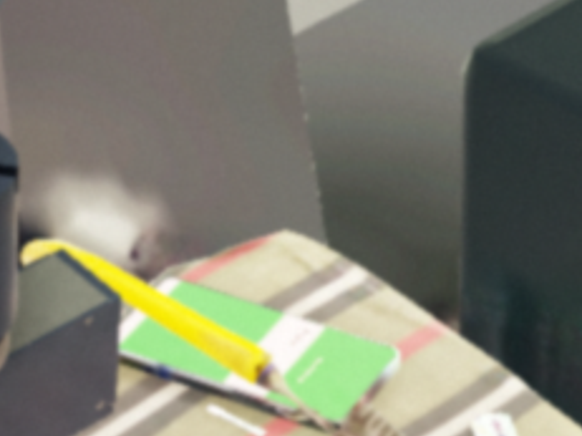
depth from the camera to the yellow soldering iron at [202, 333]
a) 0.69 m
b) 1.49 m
b
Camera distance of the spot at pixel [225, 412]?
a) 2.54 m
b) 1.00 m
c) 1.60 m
c
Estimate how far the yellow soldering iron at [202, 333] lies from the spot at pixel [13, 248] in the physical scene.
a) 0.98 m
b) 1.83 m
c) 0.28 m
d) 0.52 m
c
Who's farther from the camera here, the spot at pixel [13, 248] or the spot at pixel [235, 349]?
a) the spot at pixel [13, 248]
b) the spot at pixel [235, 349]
b
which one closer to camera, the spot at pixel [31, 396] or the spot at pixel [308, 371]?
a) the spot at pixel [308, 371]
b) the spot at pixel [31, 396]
b
